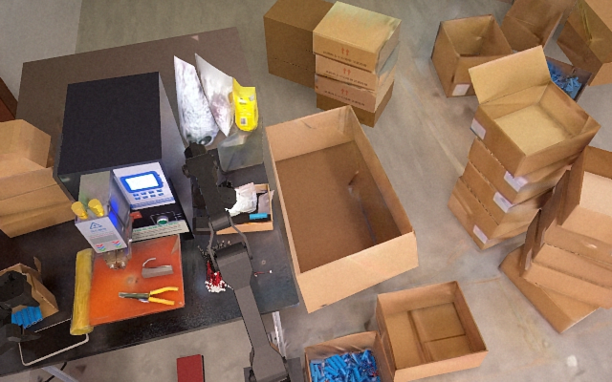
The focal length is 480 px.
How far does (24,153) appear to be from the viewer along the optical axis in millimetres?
1173

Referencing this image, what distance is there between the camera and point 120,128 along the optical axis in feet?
3.689

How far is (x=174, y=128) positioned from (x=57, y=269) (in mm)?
505

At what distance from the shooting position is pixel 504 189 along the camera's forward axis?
183.4cm

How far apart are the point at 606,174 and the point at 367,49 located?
106.9cm

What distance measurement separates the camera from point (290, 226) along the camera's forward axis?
1.982 metres

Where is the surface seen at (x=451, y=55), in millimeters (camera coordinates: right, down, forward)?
(768, -712, 2539)

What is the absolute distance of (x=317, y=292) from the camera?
1715 mm

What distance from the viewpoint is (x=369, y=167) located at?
6.966ft

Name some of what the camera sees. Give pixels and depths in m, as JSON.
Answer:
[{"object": "empty cardboard box", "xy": [448, 332], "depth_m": 1.900}, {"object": "black boxy machine", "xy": [112, 168], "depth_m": 1.065}, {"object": "carton", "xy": [572, 309], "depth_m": 1.843}]

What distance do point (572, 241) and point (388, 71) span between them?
3.831ft

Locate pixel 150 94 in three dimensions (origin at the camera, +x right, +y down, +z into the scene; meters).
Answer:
(-0.383, -0.239, 1.188)

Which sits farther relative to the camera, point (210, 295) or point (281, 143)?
point (281, 143)

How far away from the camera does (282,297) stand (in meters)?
1.274

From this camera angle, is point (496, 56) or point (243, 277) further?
point (496, 56)

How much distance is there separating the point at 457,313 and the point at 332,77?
1.250 metres

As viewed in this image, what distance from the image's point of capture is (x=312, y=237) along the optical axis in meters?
1.952

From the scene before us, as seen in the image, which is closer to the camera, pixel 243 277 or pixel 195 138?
pixel 243 277
